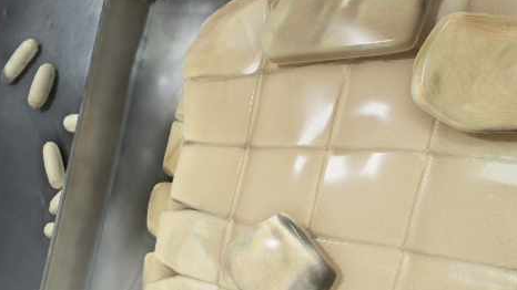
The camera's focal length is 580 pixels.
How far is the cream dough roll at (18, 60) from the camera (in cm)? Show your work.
True size ≈ 8.6 cm
Opposite edges: (3, 81), (34, 40)
Apparent size = sqrt((34 - 3)^2 + (81 - 40)^2) = 51 px
Depth = focal length * true size / apparent size = 580 * 8.6 / 51 = 97.8 cm
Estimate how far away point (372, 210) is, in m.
0.259
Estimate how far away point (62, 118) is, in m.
0.875
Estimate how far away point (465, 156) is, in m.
0.242
